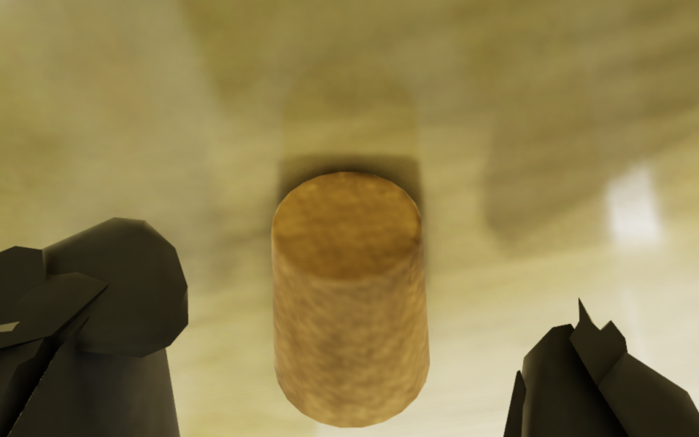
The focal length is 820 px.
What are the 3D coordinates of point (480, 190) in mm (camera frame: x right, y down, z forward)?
(17, -4, 107)

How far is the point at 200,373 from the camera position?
0.494 ft

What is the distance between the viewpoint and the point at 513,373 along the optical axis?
150 millimetres

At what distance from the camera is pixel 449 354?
0.474ft

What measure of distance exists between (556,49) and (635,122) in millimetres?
16

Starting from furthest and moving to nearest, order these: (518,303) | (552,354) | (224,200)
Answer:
(518,303), (224,200), (552,354)

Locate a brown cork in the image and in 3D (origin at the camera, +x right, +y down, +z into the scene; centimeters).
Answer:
(333,287), at (-0.2, 0.8, 9.2)

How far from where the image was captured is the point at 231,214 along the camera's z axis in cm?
11.2

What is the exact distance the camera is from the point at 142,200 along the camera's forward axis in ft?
0.360

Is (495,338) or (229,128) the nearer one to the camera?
(229,128)

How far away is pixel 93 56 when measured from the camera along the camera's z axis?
3.51 inches

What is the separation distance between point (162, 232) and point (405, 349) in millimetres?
38

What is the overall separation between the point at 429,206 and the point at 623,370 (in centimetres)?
3.9

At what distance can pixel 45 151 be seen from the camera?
0.334ft

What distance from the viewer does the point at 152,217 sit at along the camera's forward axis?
0.113 meters

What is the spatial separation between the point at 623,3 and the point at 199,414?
118 millimetres

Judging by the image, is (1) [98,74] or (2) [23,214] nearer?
(1) [98,74]

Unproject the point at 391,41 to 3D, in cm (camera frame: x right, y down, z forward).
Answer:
(0.4, -1.9, 8.7)
